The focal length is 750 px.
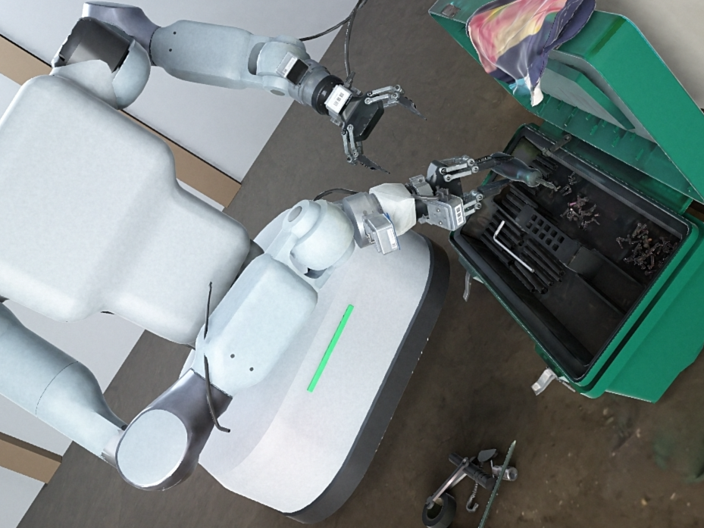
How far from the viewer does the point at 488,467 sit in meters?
1.12

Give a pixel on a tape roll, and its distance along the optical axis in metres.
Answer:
(439,525), 1.121 metres

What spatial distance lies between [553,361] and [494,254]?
0.31 metres

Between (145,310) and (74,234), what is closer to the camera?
(74,234)

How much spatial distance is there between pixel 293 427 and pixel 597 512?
50.2 centimetres

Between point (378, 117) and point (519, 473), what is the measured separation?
603 millimetres

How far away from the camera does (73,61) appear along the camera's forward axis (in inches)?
42.00

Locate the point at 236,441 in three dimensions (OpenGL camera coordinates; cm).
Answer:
(-19.2, -29.6, -125.9)

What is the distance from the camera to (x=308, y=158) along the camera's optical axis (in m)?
2.66

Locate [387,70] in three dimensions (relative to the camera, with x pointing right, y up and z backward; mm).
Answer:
(115, 624, -2433)

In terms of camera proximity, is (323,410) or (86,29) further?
(323,410)

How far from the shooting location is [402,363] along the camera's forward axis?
1307mm

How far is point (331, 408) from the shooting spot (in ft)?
4.11

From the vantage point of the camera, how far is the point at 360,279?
127.6 cm

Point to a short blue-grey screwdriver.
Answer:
(518, 170)

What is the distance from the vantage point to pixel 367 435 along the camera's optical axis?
4.194 feet

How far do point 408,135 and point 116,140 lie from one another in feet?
3.60

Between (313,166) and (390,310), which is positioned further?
(313,166)

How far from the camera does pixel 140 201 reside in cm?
106.4

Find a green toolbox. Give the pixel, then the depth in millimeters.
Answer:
(647, 105), 710 millimeters
